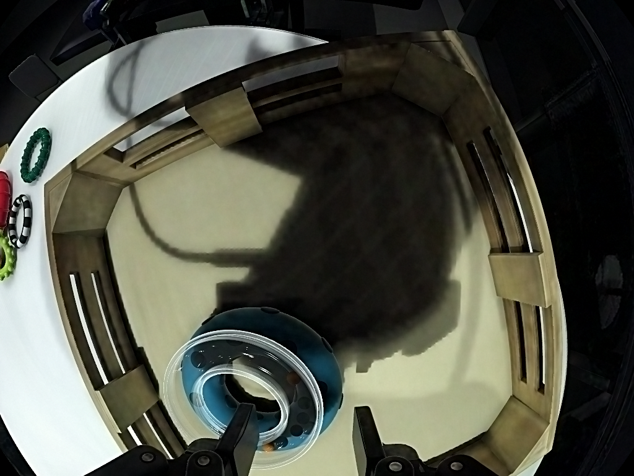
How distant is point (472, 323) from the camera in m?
0.148

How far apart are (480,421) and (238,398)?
185mm

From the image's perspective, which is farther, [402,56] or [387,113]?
[387,113]

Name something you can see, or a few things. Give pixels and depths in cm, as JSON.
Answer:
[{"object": "dark green ring", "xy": [46, 142], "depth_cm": 15.5}, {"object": "clear ring", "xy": [258, 364], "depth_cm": 9.9}]

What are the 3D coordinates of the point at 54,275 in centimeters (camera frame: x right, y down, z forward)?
(-16.0, 2.3, 10.1)

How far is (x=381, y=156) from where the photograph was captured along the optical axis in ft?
0.508

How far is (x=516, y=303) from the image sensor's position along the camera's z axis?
0.138 m

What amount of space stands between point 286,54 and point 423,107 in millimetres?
102

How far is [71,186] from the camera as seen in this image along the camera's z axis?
10.7 centimetres

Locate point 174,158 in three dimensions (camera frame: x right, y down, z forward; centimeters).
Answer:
(-9.5, -5.3, 15.2)

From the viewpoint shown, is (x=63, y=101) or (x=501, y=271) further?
(x=63, y=101)

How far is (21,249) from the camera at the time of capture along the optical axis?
157 mm

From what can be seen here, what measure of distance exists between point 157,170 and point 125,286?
0.284 ft

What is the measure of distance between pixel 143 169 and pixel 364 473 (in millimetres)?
201

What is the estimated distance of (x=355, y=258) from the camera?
151 millimetres

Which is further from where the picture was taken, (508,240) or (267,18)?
(267,18)

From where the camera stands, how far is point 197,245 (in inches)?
6.00

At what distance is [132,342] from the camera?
0.488ft
